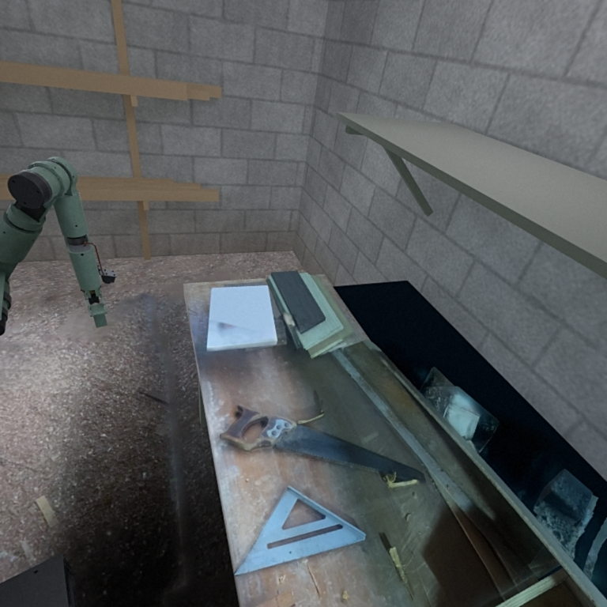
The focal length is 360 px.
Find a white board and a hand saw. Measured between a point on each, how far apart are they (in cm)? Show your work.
White board: at (233, 307), depth ~ 112.7 cm
Hand saw: at (288, 429), depth ~ 89.3 cm
Difference across the image ~ 35.0 cm
Depth difference = 112.7 - 89.3 = 23.4 cm
Straight-line distance = sqrt(difference across the image**2 + depth difference**2) = sqrt(35.0**2 + 23.4**2) = 42.1 cm
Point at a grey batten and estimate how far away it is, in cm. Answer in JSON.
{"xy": [420, 455], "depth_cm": 88.4}
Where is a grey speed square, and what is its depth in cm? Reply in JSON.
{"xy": [270, 535], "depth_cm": 70.5}
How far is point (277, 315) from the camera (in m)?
1.259
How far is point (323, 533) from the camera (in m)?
0.719
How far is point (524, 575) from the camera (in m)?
0.715
